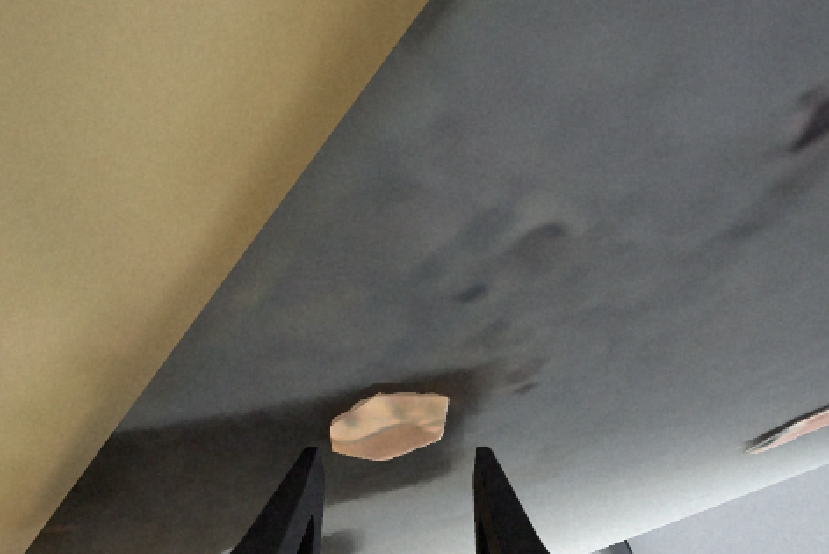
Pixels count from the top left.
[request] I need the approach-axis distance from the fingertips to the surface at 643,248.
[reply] roughly 0.6 centimetres
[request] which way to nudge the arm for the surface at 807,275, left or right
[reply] right
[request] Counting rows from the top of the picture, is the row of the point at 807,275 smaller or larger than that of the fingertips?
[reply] smaller
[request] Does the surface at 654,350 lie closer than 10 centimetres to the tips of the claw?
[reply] yep
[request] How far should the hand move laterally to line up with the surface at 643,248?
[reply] right by 4.5 centimetres
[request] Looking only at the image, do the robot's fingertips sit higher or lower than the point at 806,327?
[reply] lower
